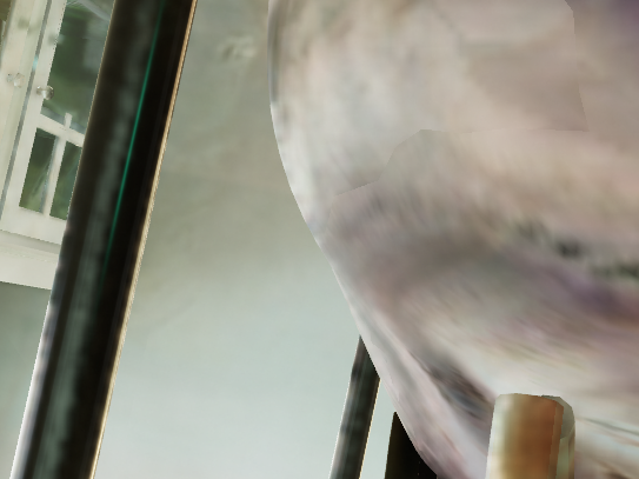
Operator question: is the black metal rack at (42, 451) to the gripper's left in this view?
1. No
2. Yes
2
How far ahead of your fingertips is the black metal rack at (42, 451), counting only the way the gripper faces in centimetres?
0.7 cm
